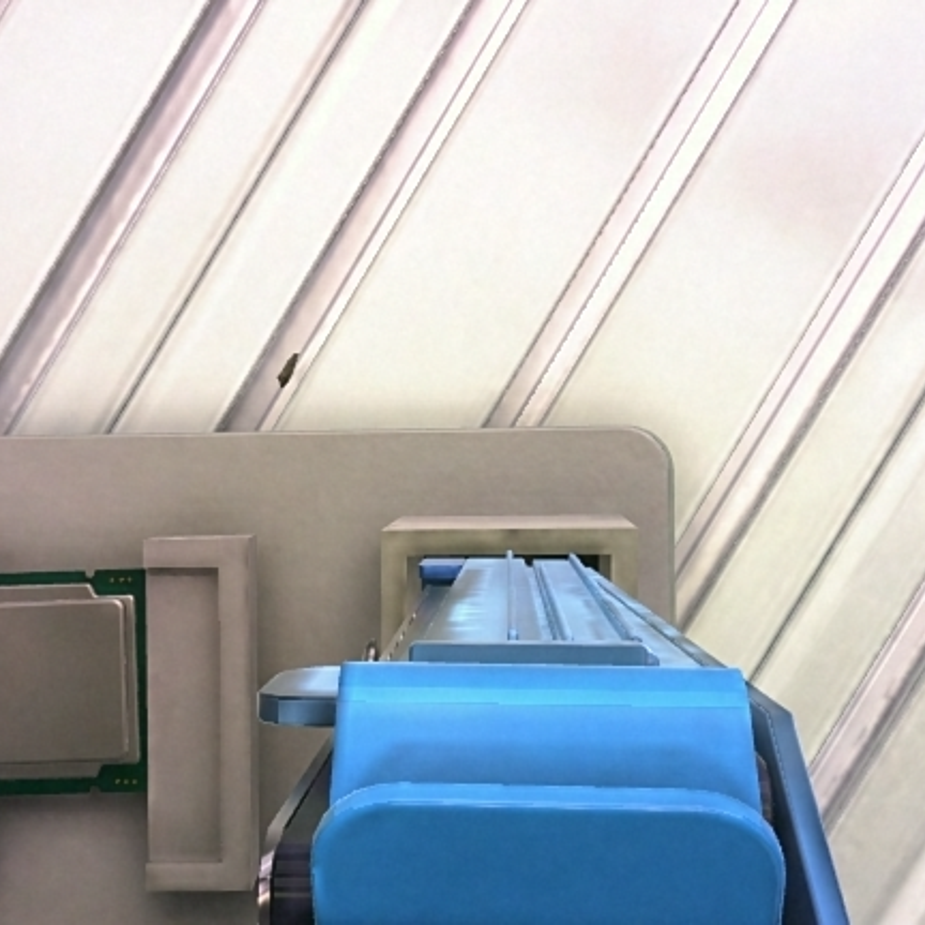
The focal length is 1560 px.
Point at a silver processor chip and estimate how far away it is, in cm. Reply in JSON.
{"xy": [20, 675], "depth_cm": 25.9}
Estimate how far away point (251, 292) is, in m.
0.28
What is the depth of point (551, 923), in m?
0.05
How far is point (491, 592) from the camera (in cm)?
15.1
